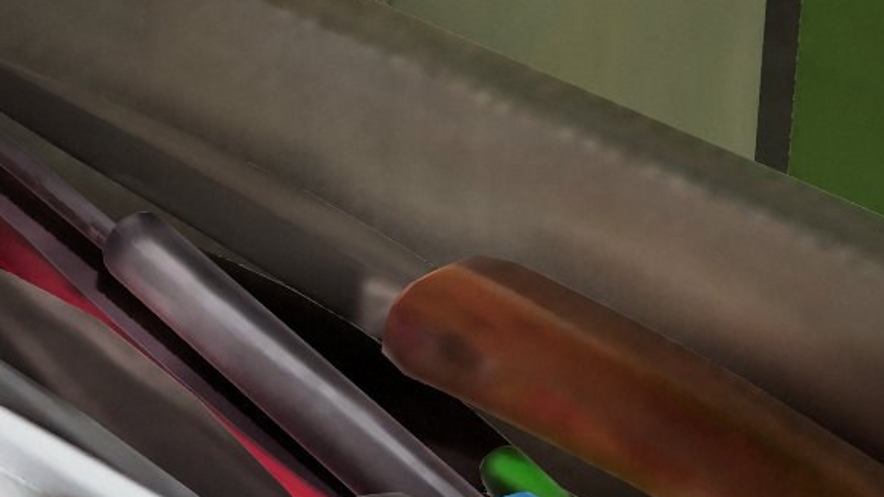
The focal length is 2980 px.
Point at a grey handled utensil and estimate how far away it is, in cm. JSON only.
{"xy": [308, 400], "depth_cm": 49.6}
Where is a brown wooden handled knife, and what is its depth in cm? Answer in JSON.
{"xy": [510, 347], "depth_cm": 48.6}
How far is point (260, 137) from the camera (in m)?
0.57
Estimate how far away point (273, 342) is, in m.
0.51
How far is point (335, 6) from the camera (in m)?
0.55
